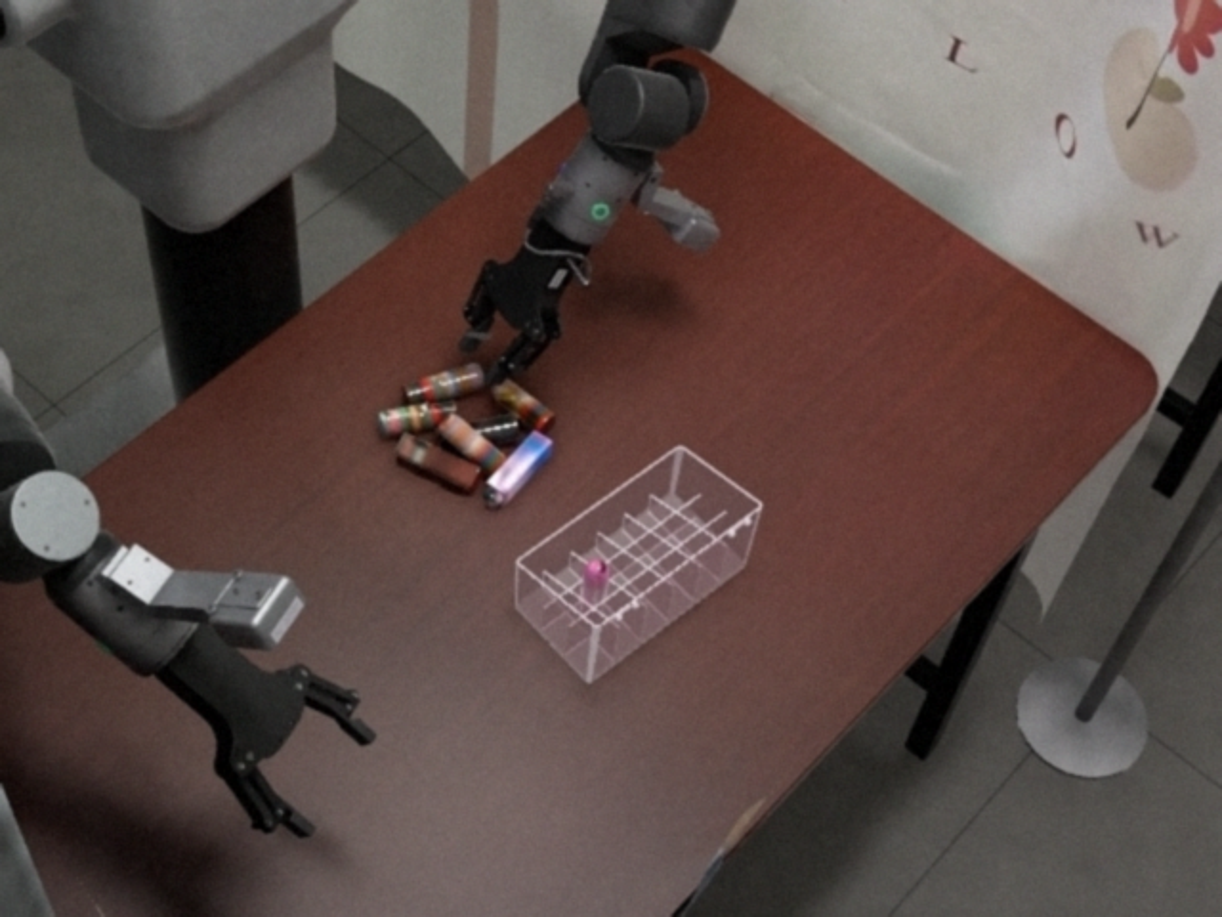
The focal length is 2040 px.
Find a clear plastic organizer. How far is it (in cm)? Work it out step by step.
Position in the image: (680, 503)
Opposite edges: (539, 632), (735, 485)
Size in pixels = √((735 − 539)² + (632 − 485)²) = 245 px
Real size ≈ 19.5 cm
Distance = focal length × real size / size in pixels = 2040 × 19.5 / 245 = 162.4 cm
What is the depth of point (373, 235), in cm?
279.6
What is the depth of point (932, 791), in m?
2.394
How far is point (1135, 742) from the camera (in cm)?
244.3
